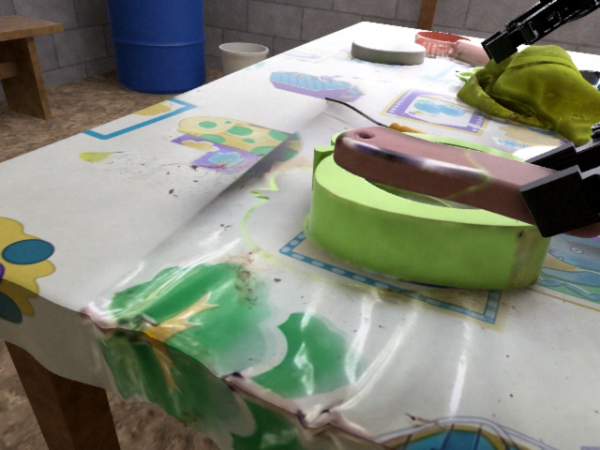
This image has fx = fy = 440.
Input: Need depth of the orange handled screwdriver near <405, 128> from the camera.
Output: 437 millimetres
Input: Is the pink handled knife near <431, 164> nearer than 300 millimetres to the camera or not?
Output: Yes
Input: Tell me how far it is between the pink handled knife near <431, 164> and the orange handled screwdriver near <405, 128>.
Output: 288 millimetres
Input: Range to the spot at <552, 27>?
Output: 337 millimetres
